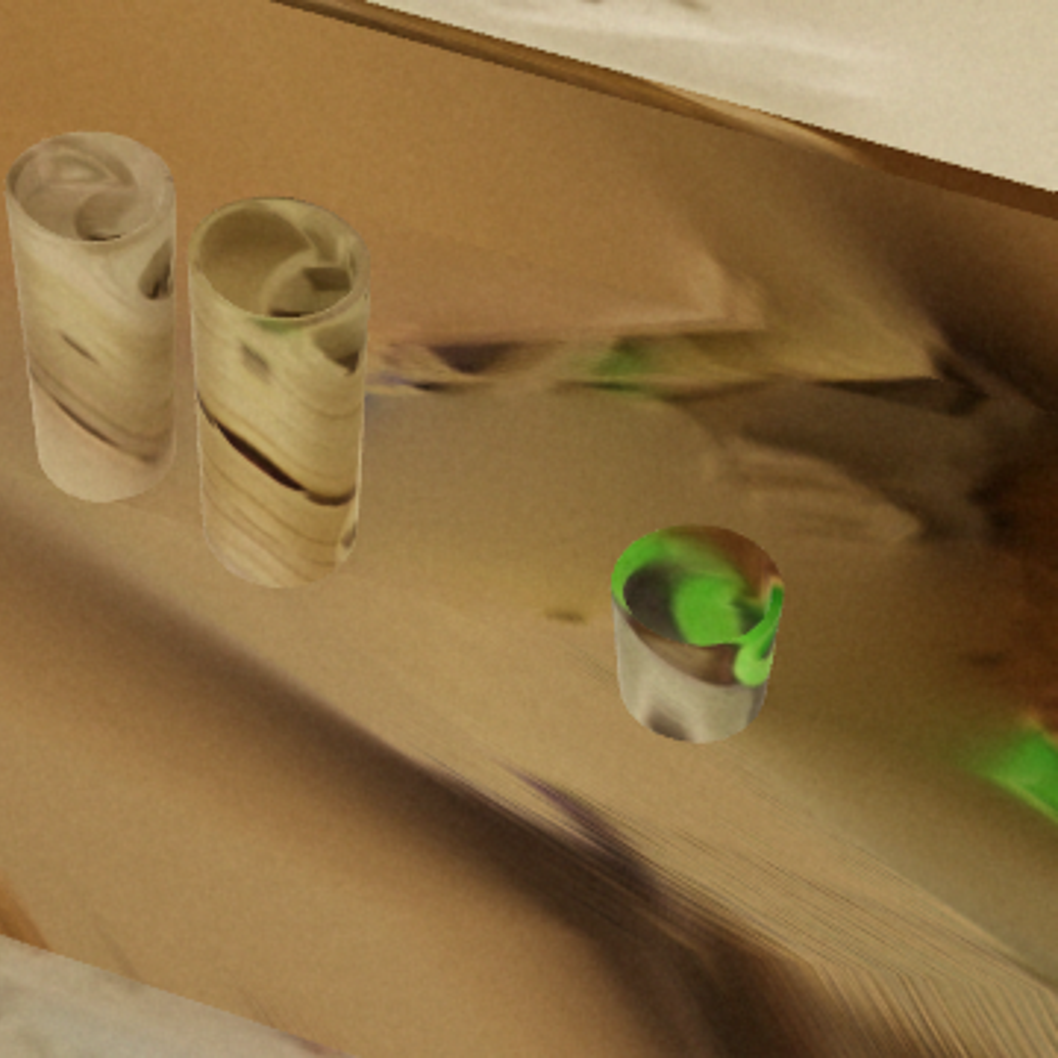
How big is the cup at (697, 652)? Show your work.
Physical span: about 11.8 cm
Opposite edges: (697, 523), (697, 743)
Span in pixels = 743 - 523 = 220 px
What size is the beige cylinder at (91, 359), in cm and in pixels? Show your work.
Physical span: about 21.0 cm
Opposite edges: (91, 132), (91, 498)
Span in pixels = 498 - 132 = 366 px
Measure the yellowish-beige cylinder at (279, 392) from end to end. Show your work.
Physical span: about 22.0 cm
Opposite edges: (279, 197), (279, 587)
Span in pixels = 587 - 197 = 390 px
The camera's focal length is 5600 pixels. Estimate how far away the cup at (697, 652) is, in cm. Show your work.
Distance = focal length * physical span / span in pixels = 5600 * 11.8 / 220 = 300.4 cm
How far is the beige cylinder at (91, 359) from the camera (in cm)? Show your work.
Distance = focal length * physical span / span in pixels = 5600 * 21.0 / 366 = 321.3 cm
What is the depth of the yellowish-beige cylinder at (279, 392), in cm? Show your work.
Distance = focal length * physical span / span in pixels = 5600 * 22.0 / 390 = 315.9 cm
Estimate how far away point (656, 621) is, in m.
2.976
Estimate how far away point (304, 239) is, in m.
3.011
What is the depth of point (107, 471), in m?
3.113
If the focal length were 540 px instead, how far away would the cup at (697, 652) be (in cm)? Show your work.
Distance = focal length * physical span / span in pixels = 540 * 11.8 / 220 = 29.0 cm
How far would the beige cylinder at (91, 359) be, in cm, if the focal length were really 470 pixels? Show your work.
Distance = focal length * physical span / span in pixels = 470 * 21.0 / 366 = 27.0 cm
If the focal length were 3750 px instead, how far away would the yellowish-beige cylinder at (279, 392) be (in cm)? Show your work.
Distance = focal length * physical span / span in pixels = 3750 * 22.0 / 390 = 211.5 cm
